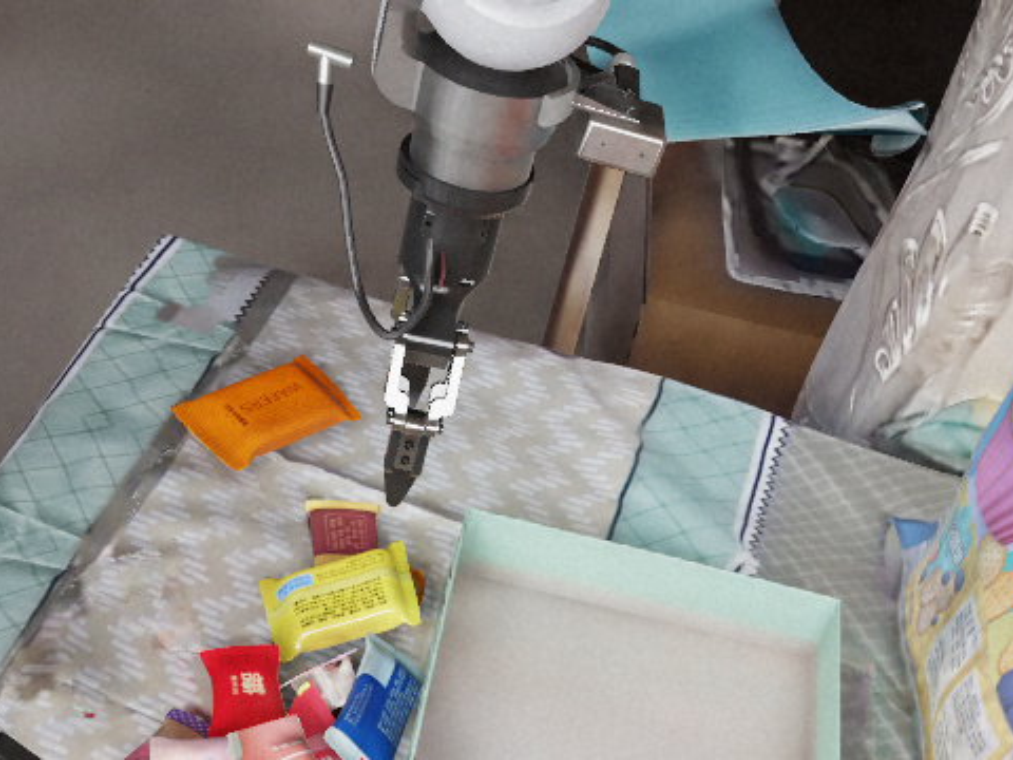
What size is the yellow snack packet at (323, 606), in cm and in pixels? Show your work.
Actual size: about 8.3 cm
Edges: (268, 622), (411, 582)
Apparent size = sqrt((411 - 268)^2 + (622 - 582)^2) = 148 px
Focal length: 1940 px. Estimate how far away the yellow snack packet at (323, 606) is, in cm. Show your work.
Distance from the camera = focal length * actual size / apparent size = 1940 * 8.3 / 148 = 108.8 cm
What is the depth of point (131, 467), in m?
1.161
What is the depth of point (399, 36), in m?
0.922
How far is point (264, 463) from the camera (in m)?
1.186
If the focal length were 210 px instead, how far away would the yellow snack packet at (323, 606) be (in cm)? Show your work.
Distance from the camera = focal length * actual size / apparent size = 210 * 8.3 / 148 = 11.8 cm
